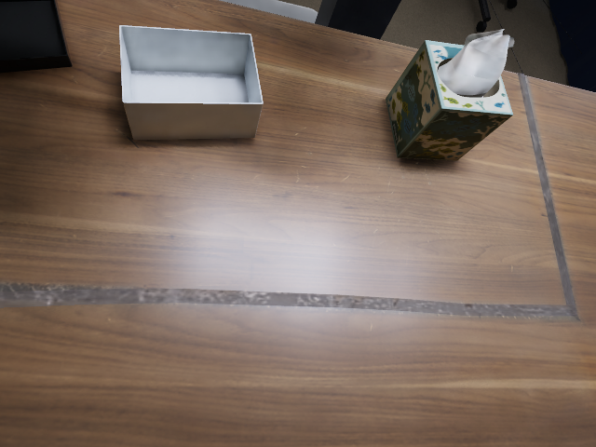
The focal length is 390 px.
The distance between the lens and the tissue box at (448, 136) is 55.0cm.
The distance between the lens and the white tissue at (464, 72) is 48.9cm.
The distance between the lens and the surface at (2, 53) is 51.0cm.
